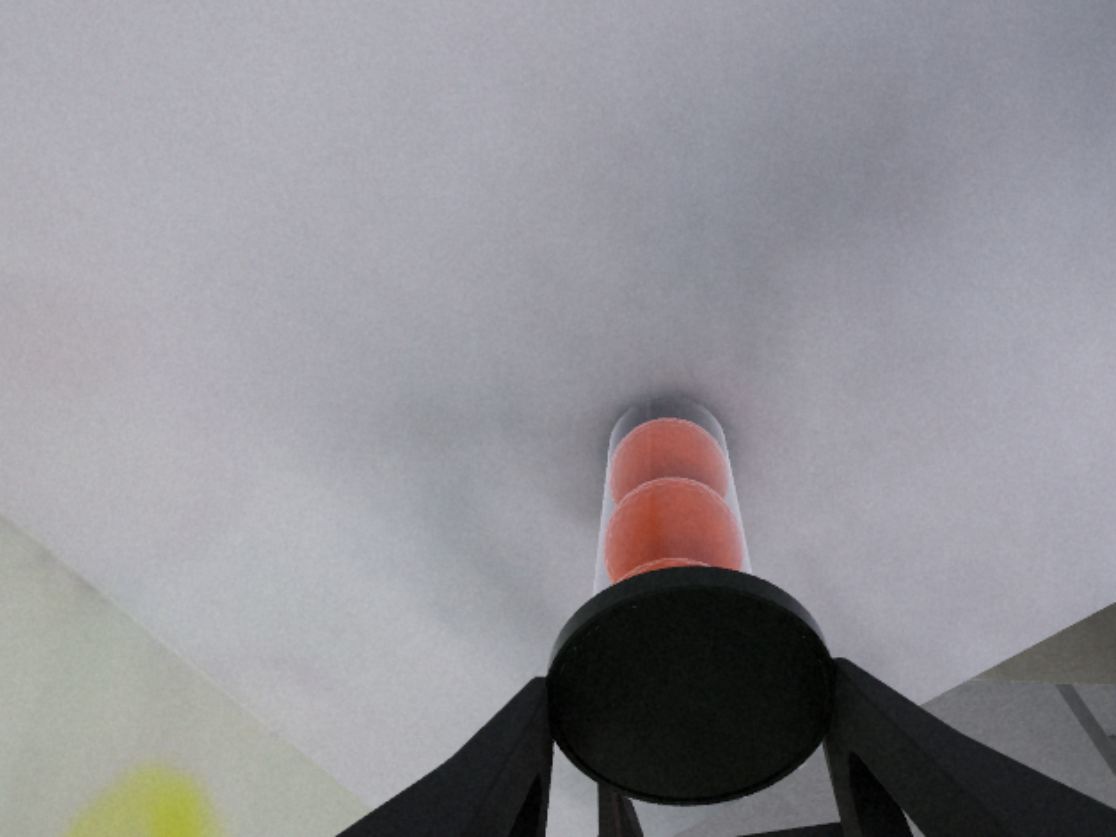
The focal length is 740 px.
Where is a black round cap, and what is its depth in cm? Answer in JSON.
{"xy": [750, 670], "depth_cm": 11.5}
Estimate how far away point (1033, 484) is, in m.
0.292
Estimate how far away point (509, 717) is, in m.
0.102
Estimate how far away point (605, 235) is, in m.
0.253
